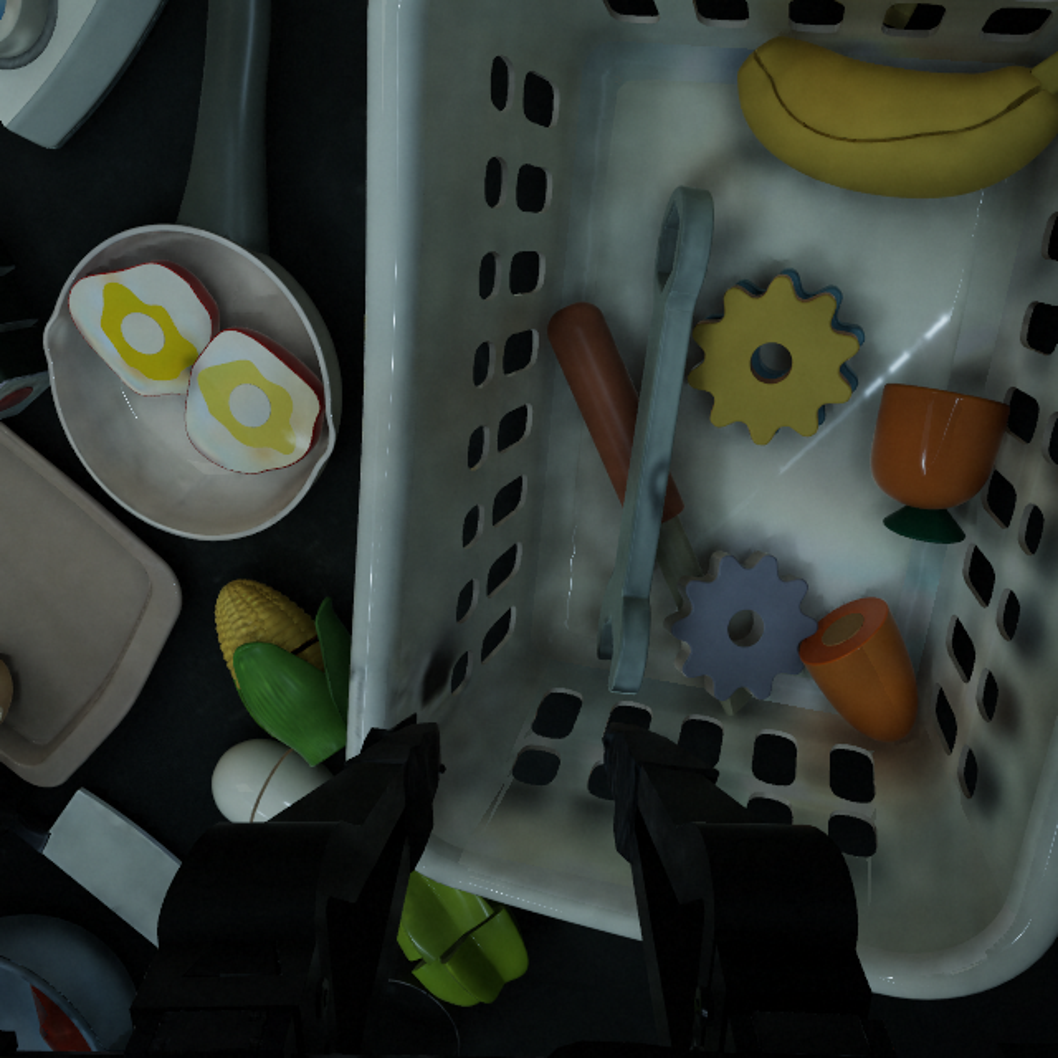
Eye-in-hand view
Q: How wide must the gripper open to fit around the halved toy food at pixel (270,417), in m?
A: around 0.053 metres
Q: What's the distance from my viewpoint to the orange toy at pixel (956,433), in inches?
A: around 11.6 inches
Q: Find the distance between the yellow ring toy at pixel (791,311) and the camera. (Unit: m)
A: around 0.313 metres
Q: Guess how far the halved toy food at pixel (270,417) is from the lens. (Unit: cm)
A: around 37.0 centimetres
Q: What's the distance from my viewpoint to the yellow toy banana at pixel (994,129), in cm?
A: around 27.1 centimetres
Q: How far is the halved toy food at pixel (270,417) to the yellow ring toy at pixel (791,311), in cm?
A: around 18.6 centimetres
